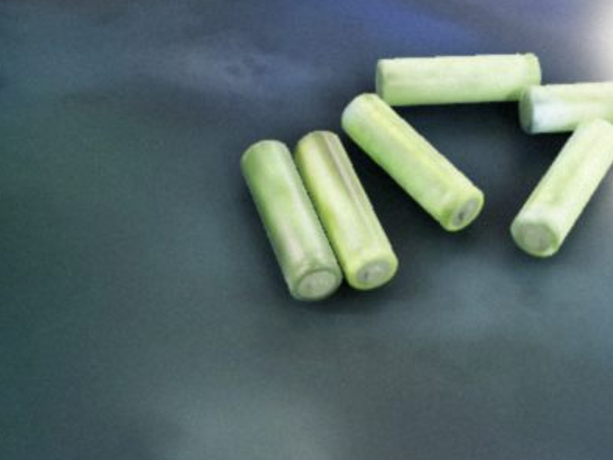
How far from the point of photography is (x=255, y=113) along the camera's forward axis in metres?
0.35

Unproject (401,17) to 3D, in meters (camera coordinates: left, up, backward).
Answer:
(-0.032, 0.071, -0.385)

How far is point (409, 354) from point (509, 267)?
4.3 centimetres

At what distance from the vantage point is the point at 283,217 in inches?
11.85

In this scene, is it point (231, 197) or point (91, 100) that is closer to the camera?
point (231, 197)

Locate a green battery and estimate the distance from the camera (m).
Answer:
[294, 214], 0.301 m

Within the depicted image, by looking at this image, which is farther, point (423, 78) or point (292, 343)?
point (423, 78)

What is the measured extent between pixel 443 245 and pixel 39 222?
111 mm

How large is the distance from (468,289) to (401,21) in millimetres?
117

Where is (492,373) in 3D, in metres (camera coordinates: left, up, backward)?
(-0.047, -0.036, -0.286)

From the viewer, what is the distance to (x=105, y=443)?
26.8 centimetres

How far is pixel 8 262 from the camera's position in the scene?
304mm

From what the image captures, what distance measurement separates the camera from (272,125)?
345mm

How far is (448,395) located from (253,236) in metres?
0.07

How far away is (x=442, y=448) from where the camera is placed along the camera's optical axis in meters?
0.27

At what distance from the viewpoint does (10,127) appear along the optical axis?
0.34m

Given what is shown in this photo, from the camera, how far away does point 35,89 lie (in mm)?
351

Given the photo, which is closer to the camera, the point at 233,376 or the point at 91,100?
the point at 233,376
